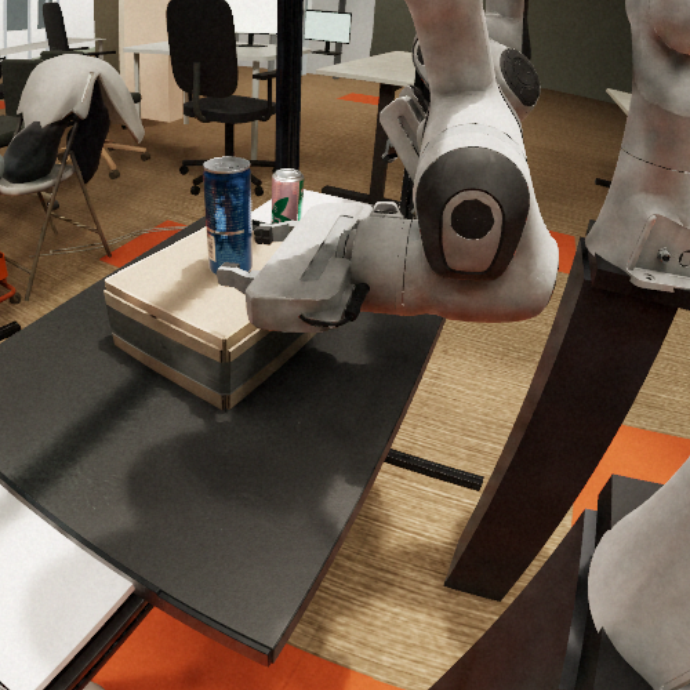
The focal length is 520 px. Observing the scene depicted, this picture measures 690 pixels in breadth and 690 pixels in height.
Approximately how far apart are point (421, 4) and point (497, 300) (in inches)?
9.85

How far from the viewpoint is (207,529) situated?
0.439 m

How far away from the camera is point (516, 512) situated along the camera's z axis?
894mm

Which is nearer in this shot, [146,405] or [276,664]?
[146,405]

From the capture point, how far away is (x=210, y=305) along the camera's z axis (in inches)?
21.27

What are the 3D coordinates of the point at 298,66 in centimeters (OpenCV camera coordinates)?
(-9.2, -58.0, 97.1)

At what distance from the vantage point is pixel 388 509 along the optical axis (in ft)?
4.222

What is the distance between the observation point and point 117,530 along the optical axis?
41.9 centimetres

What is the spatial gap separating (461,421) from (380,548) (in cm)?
51.4

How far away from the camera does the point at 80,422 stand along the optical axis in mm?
508

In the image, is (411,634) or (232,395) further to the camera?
(411,634)

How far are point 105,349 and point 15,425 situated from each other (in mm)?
161

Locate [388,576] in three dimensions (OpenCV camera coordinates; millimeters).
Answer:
(107, 544, 1135)

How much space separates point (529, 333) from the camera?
76.60 inches

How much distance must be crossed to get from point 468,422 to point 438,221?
4.172 feet

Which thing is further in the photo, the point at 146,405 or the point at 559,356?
the point at 559,356

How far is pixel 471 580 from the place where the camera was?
3.500 feet
